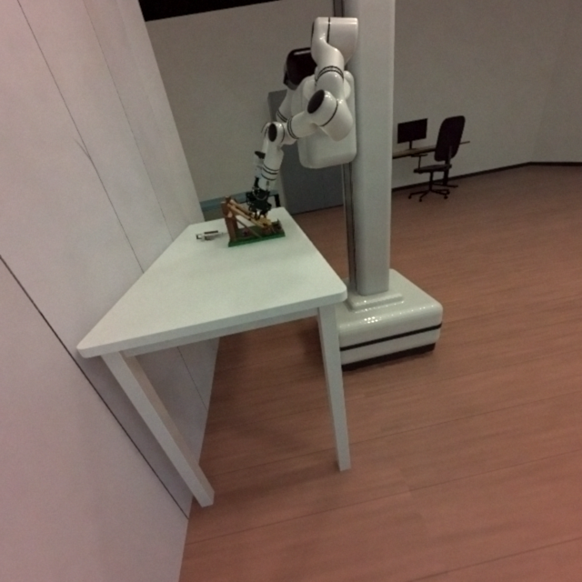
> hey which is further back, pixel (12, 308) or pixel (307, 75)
pixel (307, 75)
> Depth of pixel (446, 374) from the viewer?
~121.5 cm
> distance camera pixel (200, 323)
~55.0 cm
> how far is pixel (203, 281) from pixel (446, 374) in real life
~117.0 cm
